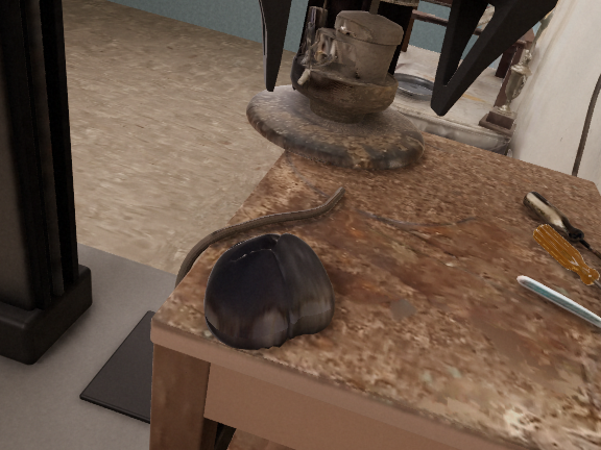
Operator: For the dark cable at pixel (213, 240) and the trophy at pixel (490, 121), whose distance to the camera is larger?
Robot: trophy
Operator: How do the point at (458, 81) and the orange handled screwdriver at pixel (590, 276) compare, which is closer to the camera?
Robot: point at (458, 81)
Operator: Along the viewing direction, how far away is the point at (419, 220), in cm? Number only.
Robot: 45.4
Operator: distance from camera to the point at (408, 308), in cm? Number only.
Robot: 35.1
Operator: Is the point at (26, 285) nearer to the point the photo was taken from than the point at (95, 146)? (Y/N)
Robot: Y
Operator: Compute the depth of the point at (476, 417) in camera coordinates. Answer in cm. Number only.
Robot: 28.5
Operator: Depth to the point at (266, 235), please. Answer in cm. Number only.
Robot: 33.7
